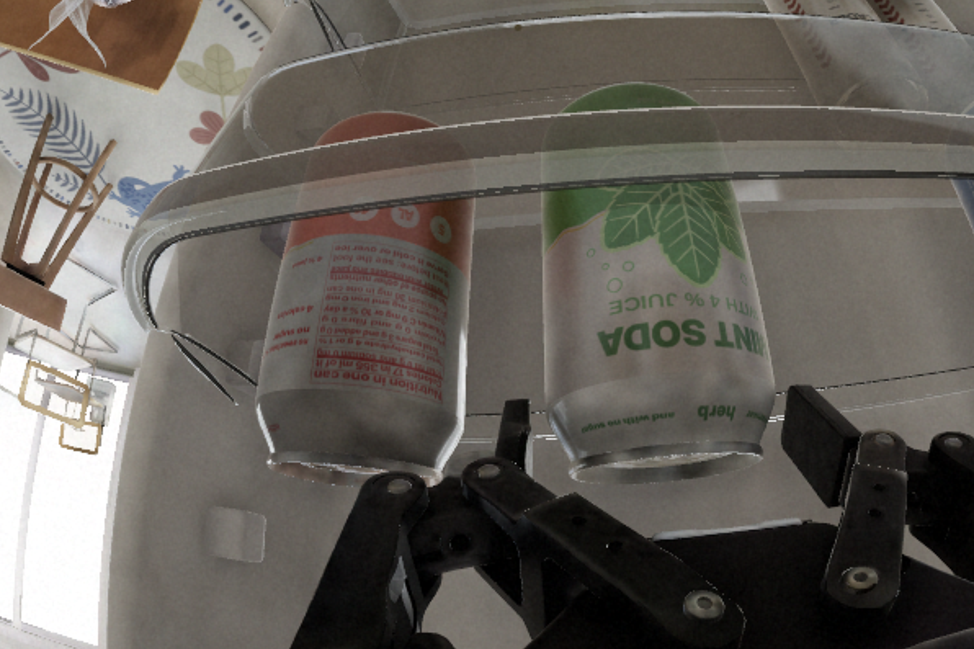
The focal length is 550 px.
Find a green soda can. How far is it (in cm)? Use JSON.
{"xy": [618, 285], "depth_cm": 13.6}
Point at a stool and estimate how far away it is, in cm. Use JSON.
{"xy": [17, 295], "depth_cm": 106.7}
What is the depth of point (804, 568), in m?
0.078
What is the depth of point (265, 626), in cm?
15.9
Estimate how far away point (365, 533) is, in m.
0.088
